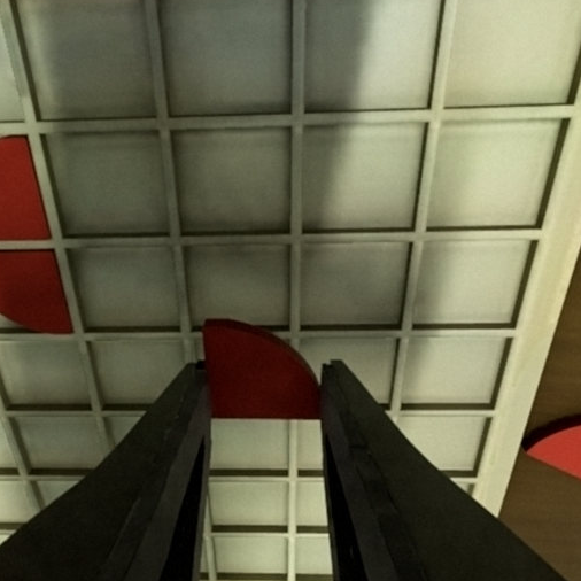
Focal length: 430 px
Seen from the camera, the surface at x=551, y=193 lies at a depth of 0.099 meters.
A straight line from the surface at x=551, y=193 to the surface at x=444, y=37 would be 0.044 meters long.
Checking the surface at x=444, y=37 against the surface at x=155, y=337, the one with less depth is the surface at x=444, y=37.
The depth of the surface at x=12, y=443 is 0.142 meters.
Measured from the camera, the surface at x=171, y=190 is 0.093 meters away.
The camera's distance to the surface at x=186, y=551 comes out to 0.084 meters.
